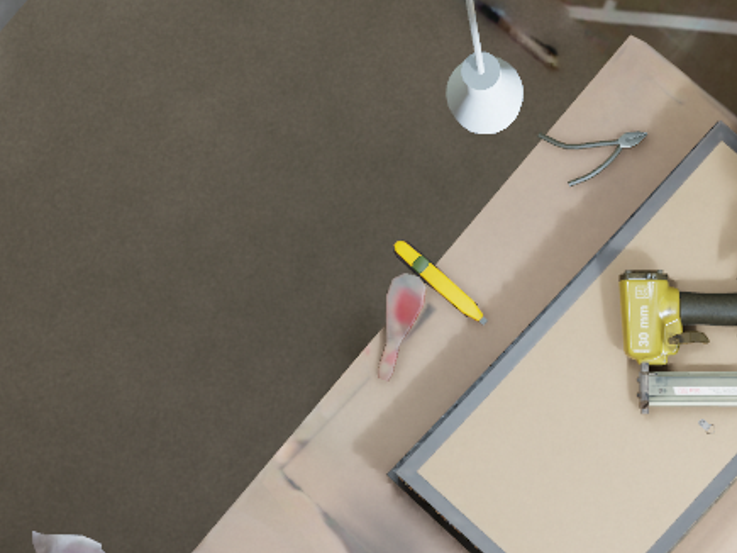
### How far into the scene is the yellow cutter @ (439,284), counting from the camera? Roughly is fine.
approx. 4.6m

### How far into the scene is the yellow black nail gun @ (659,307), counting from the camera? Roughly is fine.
approx. 4.4m

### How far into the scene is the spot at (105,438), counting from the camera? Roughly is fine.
approx. 5.5m

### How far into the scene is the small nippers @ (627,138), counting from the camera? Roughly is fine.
approx. 4.6m

